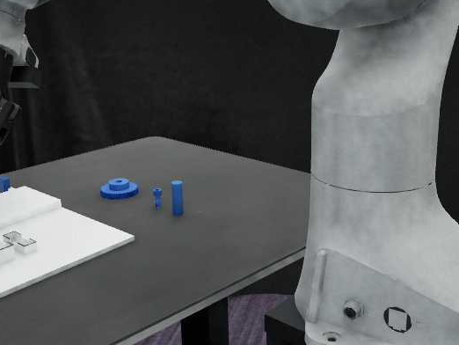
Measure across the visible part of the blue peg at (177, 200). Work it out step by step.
True span ≈ 5.3 cm
Endpoints: (176, 180), (178, 216)
Span in the image = √((178 - 176)² + (216 - 180)²) = 36 px
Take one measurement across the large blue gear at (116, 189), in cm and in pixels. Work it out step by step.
True span ≈ 6.3 cm
Endpoints: (100, 189), (138, 189)
Span in the image = 138 - 100 = 38 px
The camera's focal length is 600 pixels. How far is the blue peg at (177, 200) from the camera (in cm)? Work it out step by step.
Depth = focal length · true span / span in the image = 600 · 5.3 / 36 = 88.3 cm
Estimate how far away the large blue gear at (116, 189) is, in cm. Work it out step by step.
Depth = focal length · true span / span in the image = 600 · 6.3 / 38 = 99.5 cm
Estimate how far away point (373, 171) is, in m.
0.507
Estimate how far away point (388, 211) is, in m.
0.511
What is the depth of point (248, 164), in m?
1.111
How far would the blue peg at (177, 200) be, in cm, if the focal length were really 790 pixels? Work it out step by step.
Depth = focal length · true span / span in the image = 790 · 5.3 / 36 = 116.3 cm
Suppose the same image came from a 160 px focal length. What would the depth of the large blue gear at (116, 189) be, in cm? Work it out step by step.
Depth = focal length · true span / span in the image = 160 · 6.3 / 38 = 26.5 cm
